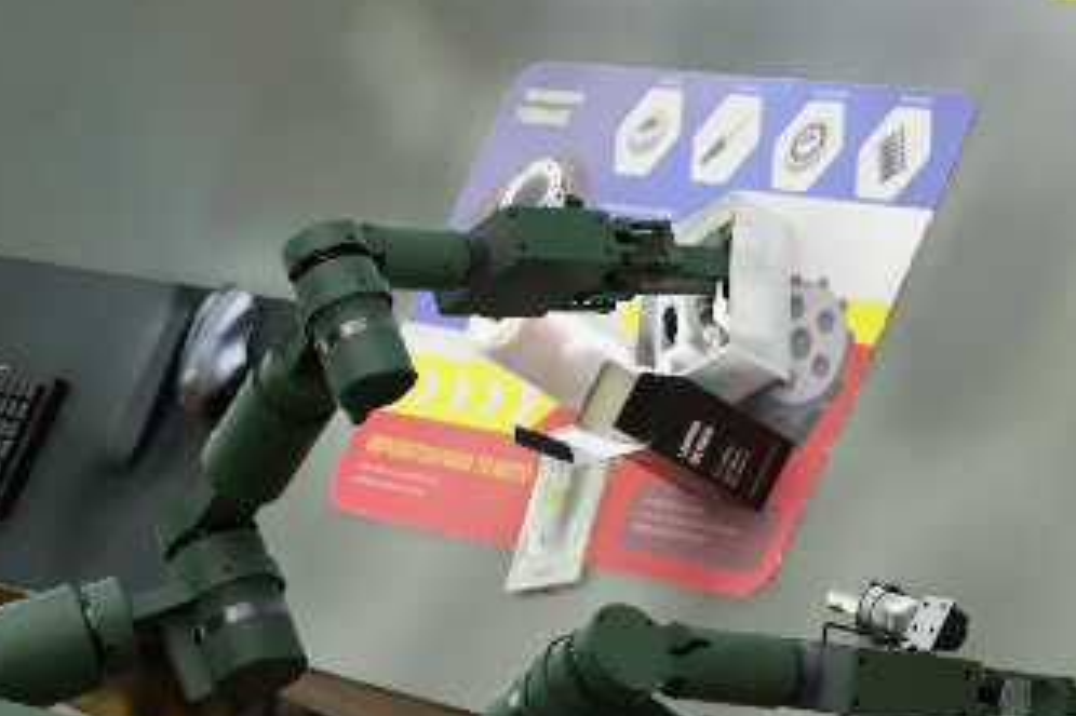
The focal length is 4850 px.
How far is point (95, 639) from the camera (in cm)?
333.7
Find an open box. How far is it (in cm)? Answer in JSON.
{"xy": [769, 302], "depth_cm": 342.5}
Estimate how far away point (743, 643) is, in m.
2.725
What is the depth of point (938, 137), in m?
3.395
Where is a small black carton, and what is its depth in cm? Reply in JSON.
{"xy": [682, 416], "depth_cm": 331.2}
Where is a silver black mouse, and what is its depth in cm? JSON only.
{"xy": [205, 364], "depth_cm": 396.5}
